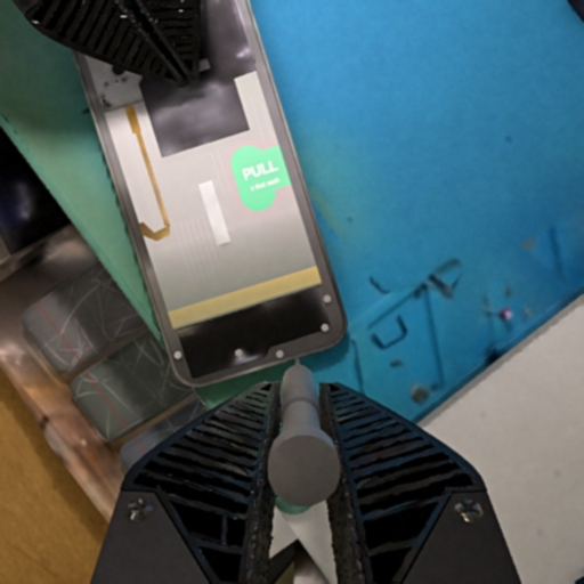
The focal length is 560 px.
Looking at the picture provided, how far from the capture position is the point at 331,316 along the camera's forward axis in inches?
8.42

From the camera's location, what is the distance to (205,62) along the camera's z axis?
0.685 feet

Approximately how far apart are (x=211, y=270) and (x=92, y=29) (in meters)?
0.09

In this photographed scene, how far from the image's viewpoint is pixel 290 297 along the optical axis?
213 millimetres

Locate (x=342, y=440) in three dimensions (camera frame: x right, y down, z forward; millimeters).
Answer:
(11, 31, 116)

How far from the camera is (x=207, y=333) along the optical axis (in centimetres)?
21.3

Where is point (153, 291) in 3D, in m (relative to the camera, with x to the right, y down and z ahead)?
(-0.053, 0.000, 0.214)

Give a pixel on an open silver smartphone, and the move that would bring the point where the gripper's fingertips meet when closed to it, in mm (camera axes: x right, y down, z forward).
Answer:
(228, 140), offset (-26, -85, 60)

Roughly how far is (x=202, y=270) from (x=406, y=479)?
12.8 centimetres

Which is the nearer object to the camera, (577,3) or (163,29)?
(163,29)

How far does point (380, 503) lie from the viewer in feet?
0.33

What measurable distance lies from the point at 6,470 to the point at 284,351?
20.6cm

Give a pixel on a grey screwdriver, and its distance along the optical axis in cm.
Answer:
(301, 472), 9.7 cm

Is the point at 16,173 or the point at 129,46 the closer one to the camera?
the point at 129,46

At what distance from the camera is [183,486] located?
10.3cm

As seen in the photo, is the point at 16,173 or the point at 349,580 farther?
the point at 16,173

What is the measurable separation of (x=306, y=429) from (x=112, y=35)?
0.504 ft

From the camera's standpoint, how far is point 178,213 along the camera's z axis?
0.695 ft

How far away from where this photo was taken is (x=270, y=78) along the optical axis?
20.9cm
